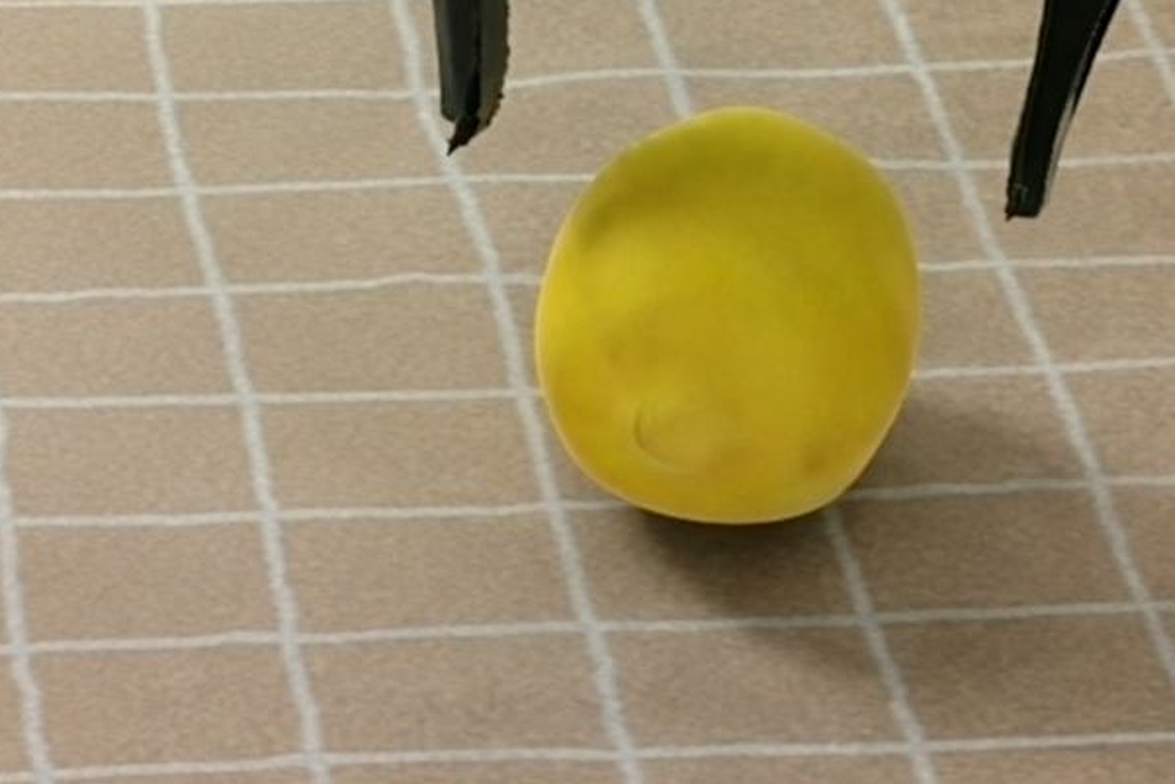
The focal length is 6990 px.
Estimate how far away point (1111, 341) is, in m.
1.248
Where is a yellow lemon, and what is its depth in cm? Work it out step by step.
Position in the image: (747, 261)
Edge pixels: (679, 517), (780, 113)
Apparent size = sqrt((780 - 679)^2 + (517 - 113)^2) = 416 px
Physical size: about 7.2 cm
Depth = focal length * physical size / apparent size = 6990 * 7.2 / 416 = 121.0 cm
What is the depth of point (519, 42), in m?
1.343
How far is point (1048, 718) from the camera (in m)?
1.137
